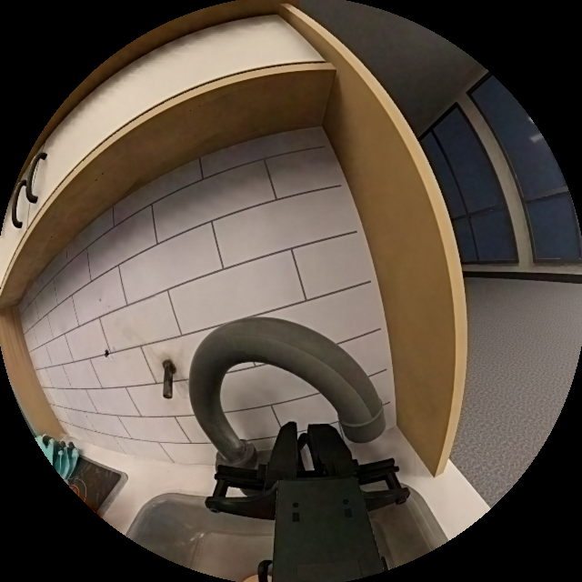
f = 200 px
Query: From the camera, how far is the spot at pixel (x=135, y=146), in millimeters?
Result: About 83 millimeters.
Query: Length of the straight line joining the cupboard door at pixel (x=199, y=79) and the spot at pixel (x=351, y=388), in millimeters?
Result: Roughly 184 millimeters in a straight line.
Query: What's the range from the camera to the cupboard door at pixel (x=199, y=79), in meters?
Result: About 0.066 meters from the camera.
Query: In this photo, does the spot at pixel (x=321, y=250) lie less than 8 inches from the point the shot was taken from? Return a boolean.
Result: true
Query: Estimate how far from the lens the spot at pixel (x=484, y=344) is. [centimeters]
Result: Depth: 93.7 centimeters.
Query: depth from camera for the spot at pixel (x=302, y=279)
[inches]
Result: Close to 5.5 inches.
